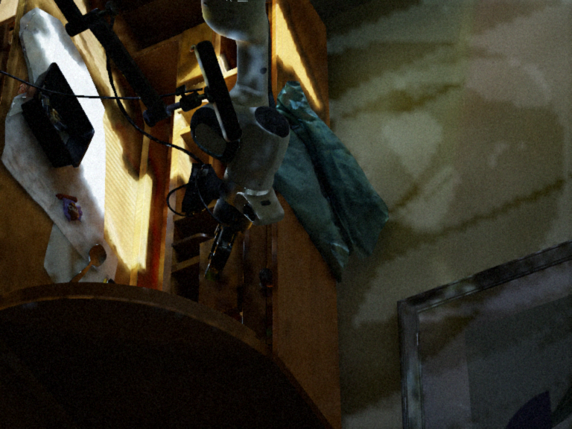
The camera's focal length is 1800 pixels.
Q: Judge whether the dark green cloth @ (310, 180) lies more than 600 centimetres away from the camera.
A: No
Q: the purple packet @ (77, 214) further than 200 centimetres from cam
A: Yes
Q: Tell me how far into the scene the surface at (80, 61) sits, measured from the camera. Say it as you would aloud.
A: Three hundred eighty-five centimetres
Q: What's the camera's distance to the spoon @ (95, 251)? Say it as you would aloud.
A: Three hundred fifty-eight centimetres
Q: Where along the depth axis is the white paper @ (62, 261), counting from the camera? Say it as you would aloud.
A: Three hundred forty-five centimetres
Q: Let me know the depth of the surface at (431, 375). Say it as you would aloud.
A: Three hundred thirty centimetres
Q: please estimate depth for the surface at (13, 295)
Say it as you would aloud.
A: Three hundred nine centimetres
